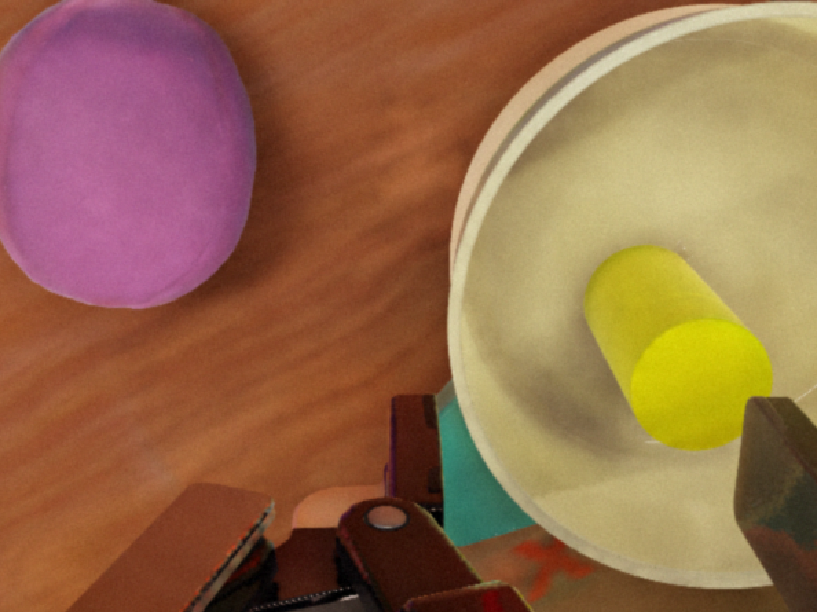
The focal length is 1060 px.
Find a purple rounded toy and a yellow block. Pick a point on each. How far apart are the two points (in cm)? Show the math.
Purple rounded toy: at (73, 116), depth ~ 20.3 cm
Yellow block: at (703, 387), depth ~ 21.8 cm
Difference in the image plane ~ 13.5 cm
Depth difference = 21.8 - 20.3 = 1.5 cm
Distance = sqrt(difference in the image plane**2 + depth difference**2) = sqrt(13.5**2 + 1.5**2) = 13.6 cm
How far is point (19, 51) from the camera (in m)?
0.21
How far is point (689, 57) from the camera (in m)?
0.25
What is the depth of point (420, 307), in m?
0.28
